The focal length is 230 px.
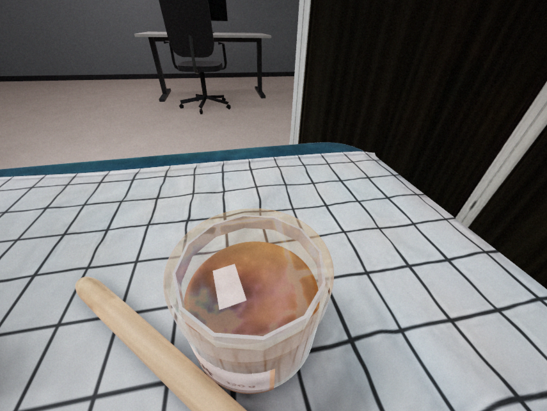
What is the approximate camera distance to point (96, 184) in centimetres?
29.3

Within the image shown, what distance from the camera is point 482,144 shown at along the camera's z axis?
2.051 feet

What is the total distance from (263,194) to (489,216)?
0.777 meters

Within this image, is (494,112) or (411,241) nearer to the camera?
(411,241)

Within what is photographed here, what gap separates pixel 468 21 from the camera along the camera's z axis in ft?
1.538

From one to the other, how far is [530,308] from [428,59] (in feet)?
1.737

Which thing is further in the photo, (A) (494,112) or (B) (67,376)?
(A) (494,112)

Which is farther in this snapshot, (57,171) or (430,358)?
(57,171)

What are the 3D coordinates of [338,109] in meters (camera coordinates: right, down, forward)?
(0.154, -0.228, 0.564)

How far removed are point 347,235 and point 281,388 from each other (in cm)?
14.2

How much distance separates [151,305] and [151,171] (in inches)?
8.18

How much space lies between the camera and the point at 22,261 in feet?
0.643

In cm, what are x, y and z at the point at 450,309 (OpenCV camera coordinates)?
(13.0, 7.7, 17.0)

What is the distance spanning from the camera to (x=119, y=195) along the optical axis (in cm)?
27.4

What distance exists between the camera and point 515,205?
0.624 meters

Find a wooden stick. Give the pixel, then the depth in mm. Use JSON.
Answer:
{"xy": [208, 410], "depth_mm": 110}

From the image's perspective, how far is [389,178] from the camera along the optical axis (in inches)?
12.45

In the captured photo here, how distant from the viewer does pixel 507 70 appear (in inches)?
20.56
